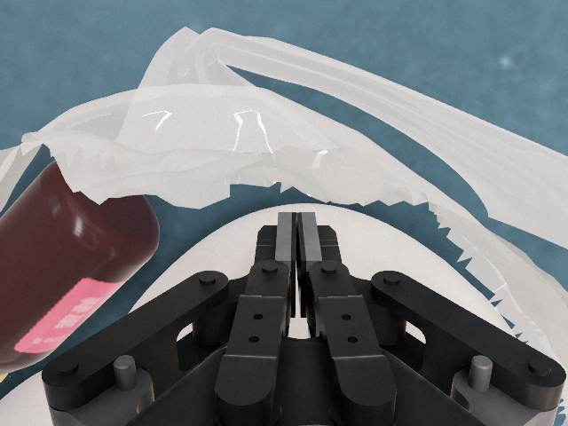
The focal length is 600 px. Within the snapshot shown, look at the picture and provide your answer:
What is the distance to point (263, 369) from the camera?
13.2 centimetres

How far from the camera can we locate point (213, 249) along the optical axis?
277 millimetres

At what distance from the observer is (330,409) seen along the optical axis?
131mm

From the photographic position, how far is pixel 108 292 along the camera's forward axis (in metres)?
0.249

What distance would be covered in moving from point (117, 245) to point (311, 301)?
0.088 meters

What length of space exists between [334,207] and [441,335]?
0.119 m

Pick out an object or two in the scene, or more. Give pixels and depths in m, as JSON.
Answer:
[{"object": "translucent plastic bag", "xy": [174, 130], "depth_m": 0.223}]

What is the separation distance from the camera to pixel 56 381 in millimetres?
139

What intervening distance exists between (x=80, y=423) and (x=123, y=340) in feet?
0.073

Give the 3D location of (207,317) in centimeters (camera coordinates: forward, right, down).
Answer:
(17.5, -2.2, 3.0)

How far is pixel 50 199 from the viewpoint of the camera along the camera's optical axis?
0.226 meters

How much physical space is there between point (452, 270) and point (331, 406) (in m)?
0.150

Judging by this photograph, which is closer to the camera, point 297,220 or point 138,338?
point 138,338

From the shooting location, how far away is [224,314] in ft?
0.578

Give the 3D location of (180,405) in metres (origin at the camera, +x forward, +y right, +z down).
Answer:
(0.134, -0.023, 0.043)

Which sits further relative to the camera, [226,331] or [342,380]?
[226,331]

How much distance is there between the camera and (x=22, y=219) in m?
0.231

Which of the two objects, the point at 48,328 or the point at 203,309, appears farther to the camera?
the point at 48,328
